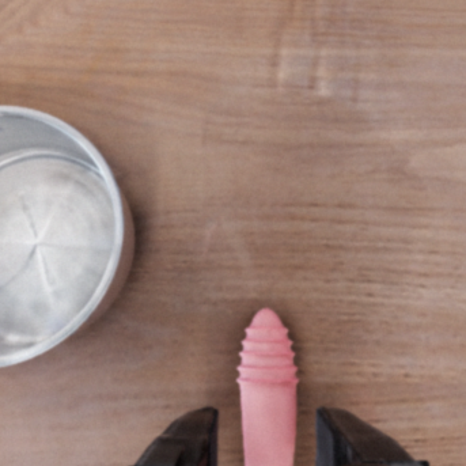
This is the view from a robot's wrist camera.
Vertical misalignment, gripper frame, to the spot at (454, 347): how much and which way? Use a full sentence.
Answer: In the tool frame, the up-or-down offset from the tool line to the spot at (454, 347) is 3.3 cm up.
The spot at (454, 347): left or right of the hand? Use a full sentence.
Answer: To grasp the spot at (454, 347), the jaws have to slide right.
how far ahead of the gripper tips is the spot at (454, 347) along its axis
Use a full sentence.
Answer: In the pointing direction, the distance still to close between the jaws and the spot at (454, 347) is 1.5 cm.
